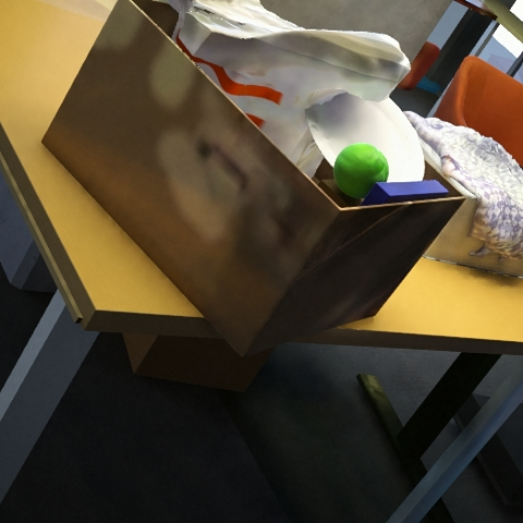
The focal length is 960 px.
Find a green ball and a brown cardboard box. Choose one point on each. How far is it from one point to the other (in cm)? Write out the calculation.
Green ball: pixel (373, 166), depth ≈ 133.0 cm
Brown cardboard box: pixel (113, 125), depth ≈ 138.4 cm
Difference across the image ≈ 37.8 cm
Depth difference = 138.4 − 133.0 = 5.4 cm
Total distance = √(difference across the image² + depth difference²) = √(37.8² + 5.4²) = 38.2 cm
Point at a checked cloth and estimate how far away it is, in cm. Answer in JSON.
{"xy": [484, 163], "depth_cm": 213.1}
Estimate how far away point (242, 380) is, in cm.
251.8
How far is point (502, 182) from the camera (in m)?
2.09
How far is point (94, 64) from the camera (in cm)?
139.5
